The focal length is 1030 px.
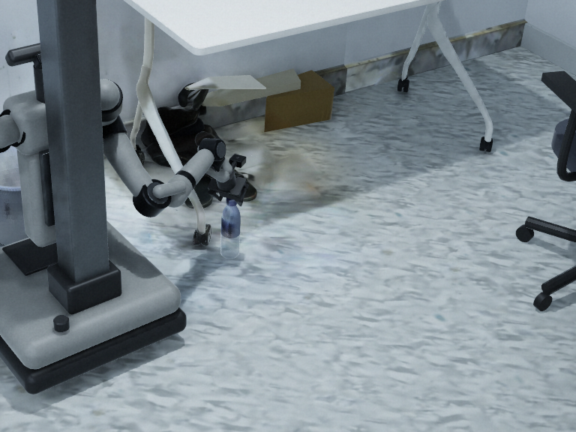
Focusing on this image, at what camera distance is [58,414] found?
2676 mm

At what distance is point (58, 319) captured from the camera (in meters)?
2.638

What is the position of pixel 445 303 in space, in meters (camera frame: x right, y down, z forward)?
(0.484, 0.268, 3.156)

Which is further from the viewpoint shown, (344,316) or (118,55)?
(118,55)

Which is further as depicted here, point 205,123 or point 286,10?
point 205,123

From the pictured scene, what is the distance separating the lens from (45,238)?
8.912 ft

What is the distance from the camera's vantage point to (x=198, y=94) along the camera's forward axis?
3.768m

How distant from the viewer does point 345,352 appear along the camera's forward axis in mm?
2943

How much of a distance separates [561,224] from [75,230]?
1768 millimetres

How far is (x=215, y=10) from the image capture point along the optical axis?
3.037 meters

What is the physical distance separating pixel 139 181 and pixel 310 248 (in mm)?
798

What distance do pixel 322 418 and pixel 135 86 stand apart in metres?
1.537

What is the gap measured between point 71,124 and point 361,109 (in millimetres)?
1933

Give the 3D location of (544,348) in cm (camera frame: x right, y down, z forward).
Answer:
(75.0, 38.7, 300.8)

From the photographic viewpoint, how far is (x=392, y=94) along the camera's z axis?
4297 mm

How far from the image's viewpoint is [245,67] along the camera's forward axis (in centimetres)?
394.3

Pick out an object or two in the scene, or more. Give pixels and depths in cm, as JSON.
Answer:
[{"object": "water bottle", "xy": [232, 251], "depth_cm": 326.0}, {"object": "white table", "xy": [245, 22], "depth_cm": 297.3}]

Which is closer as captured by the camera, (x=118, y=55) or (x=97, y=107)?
(x=97, y=107)
